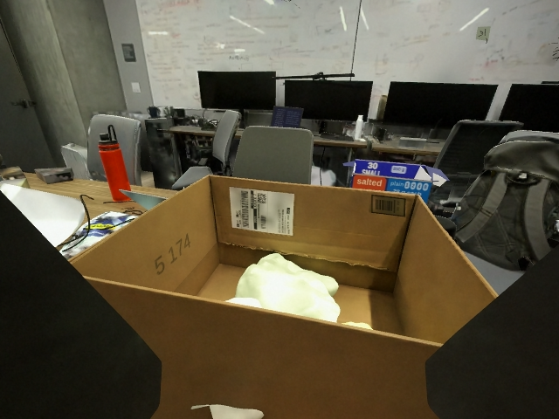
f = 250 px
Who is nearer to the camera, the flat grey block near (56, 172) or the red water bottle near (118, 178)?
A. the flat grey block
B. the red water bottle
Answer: B. the red water bottle
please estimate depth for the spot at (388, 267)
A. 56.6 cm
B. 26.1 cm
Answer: A. 56.6 cm
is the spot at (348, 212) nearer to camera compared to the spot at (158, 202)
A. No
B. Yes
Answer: B. Yes
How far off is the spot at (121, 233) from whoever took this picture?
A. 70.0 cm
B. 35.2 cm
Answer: B. 35.2 cm
